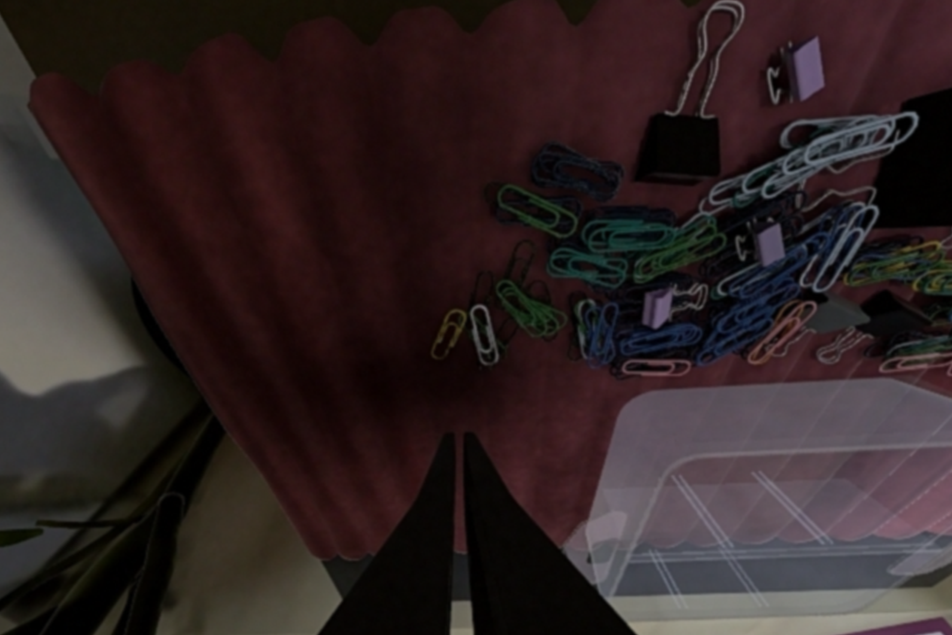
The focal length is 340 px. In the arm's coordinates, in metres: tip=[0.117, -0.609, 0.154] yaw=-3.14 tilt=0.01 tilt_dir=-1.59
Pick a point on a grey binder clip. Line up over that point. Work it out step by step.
Grey binder clip: pixel (843, 312)
Going straight down, the gripper lands at: (455, 351)
Gap right in the image ~ 0.151 m
Gap up in the image ~ 0.025 m
Image right, in the arm's axes = (cos(yaw), sin(yaw)) = (cos(-3.14), sin(-3.14)) = (-1.000, -0.002)
Image up, in the arm's axes = (-sin(yaw), cos(yaw)) = (0.002, -1.000)
Move = gap right * image right + gap up * image up = 0.151 * (-1.000, -0.002) + 0.025 * (0.002, -1.000) = (-0.151, -0.025) m
New position = tip + move = (0.117, -0.609) + (-0.151, -0.025) = (-0.034, -0.634) m
Length of the move = sqrt((-0.151)**2 + (-0.025)**2) = 0.153 m
Lined up already (within 0.02 m)? 0.153 >= 0.02, so no
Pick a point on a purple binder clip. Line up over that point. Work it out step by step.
Purple binder clip: pixel (654, 318)
Going straight down, the gripper lands at: (455, 351)
Gap right in the image ~ 0.075 m
Gap up in the image ~ 0.024 m
Image right, in the arm's axes = (cos(yaw), sin(yaw)) = (cos(-3.14), sin(-3.14)) = (-1.000, -0.002)
Image up, in the arm's axes = (-sin(yaw), cos(yaw)) = (0.002, -1.000)
Move = gap right * image right + gap up * image up = 0.075 * (-1.000, -0.002) + 0.024 * (0.002, -1.000) = (-0.075, -0.024) m
New position = tip + move = (0.117, -0.609) + (-0.075, -0.024) = (0.042, -0.633) m
Length of the move = sqrt((-0.075)**2 + (-0.024)**2) = 0.079 m
Lined up already (within 0.02 m)? 0.079 >= 0.02, so no
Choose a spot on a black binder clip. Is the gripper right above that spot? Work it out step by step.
Black binder clip: pixel (665, 163)
Going straight down, the gripper lands at: (455, 351)
Gap right in the image ~ 0.062 m
Gap up in the image ~ 0.074 m
Image right, in the arm's axes = (cos(yaw), sin(yaw)) = (cos(-3.14), sin(-3.14)) = (-1.000, -0.002)
Image up, in the arm's axes = (-sin(yaw), cos(yaw)) = (0.002, -1.000)
Move = gap right * image right + gap up * image up = 0.062 * (-1.000, -0.002) + 0.074 * (0.002, -1.000) = (-0.062, -0.074) m
New position = tip + move = (0.117, -0.609) + (-0.062, -0.074) = (0.055, -0.683) m
Length of the move = sqrt((-0.062)**2 + (-0.074)**2) = 0.097 m
Lined up (within 0.02 m)? 0.097 >= 0.02, so no
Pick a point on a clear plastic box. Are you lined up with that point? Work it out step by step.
Clear plastic box: pixel (785, 510)
Going straight down, the gripper lands at: (455, 351)
Gap right in the image ~ 0.172 m
Gap up in the image ~ -0.079 m
Image right, in the arm's axes = (cos(yaw), sin(yaw)) = (cos(-3.14), sin(-3.14)) = (-1.000, -0.002)
Image up, in the arm's axes = (-sin(yaw), cos(yaw)) = (0.002, -1.000)
Move = gap right * image right + gap up * image up = 0.172 * (-1.000, -0.002) + (-0.079) * (0.002, -1.000) = (-0.172, 0.079) m
New position = tip + move = (0.117, -0.609) + (-0.172, 0.079) = (-0.055, -0.530) m
Length of the move = sqrt((-0.172)**2 + 0.079**2) = 0.189 m
Lined up (within 0.02 m)? 0.189 >= 0.02, so no
